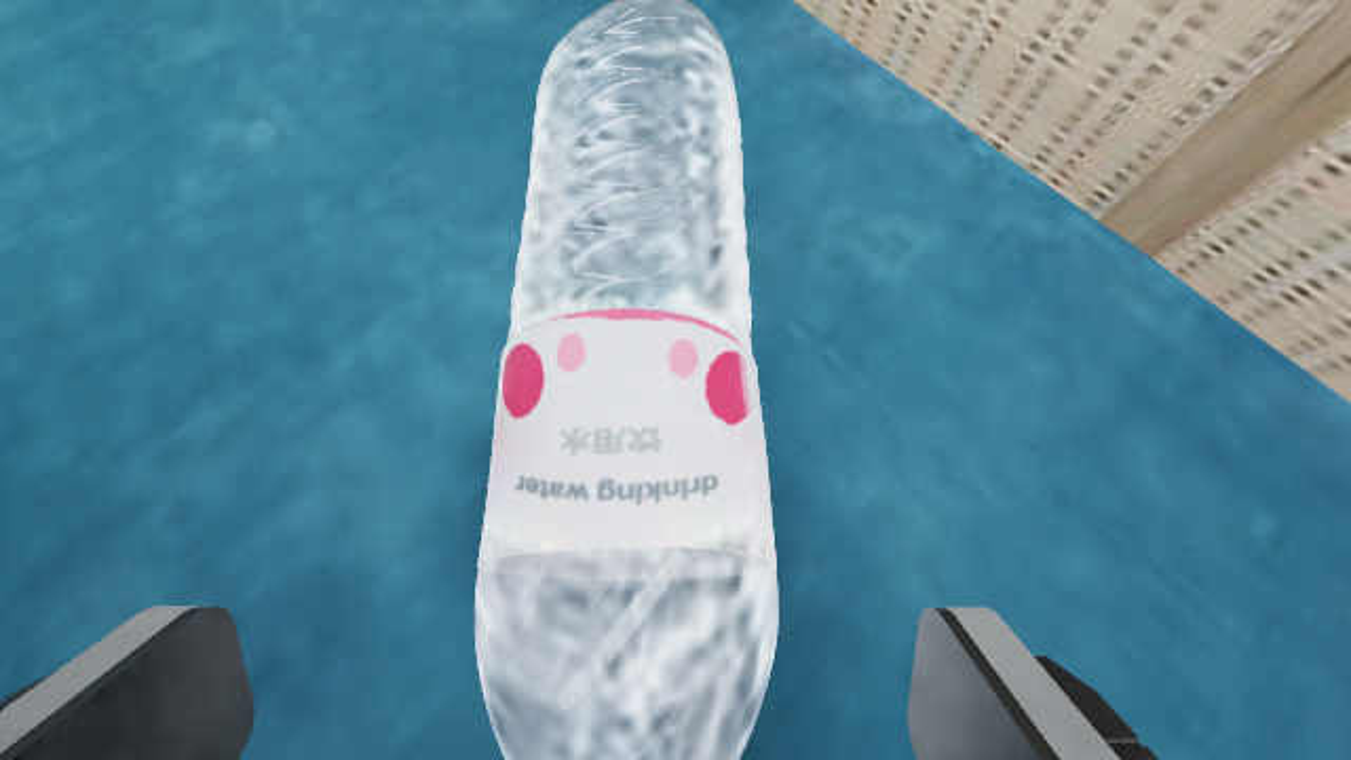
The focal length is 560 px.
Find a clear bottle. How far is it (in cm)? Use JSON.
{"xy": [638, 547], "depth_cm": 9.2}
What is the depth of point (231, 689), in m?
0.069
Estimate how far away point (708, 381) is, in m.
0.110
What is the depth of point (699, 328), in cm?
11.3
